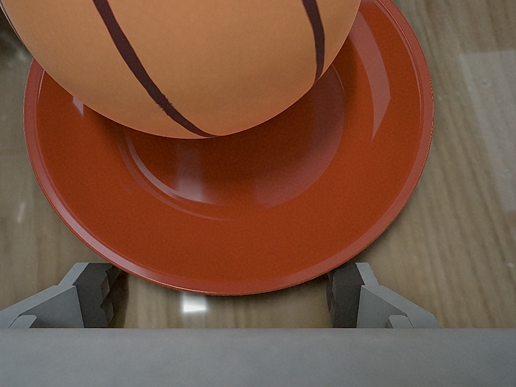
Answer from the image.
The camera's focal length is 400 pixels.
The spot at [435, 200] sits on which side of the fingers, left or right?
Answer: From what I can see, right.
Which of the spot at [245, 146] and the spot at [502, 270] is closer to the fingertips of the robot arm?
Answer: It's the spot at [245, 146].
Teleop check — nudging the hand 4 centimetres forward, would it still be short of the spot at [435, 200]? Return a boolean.
Answer: False
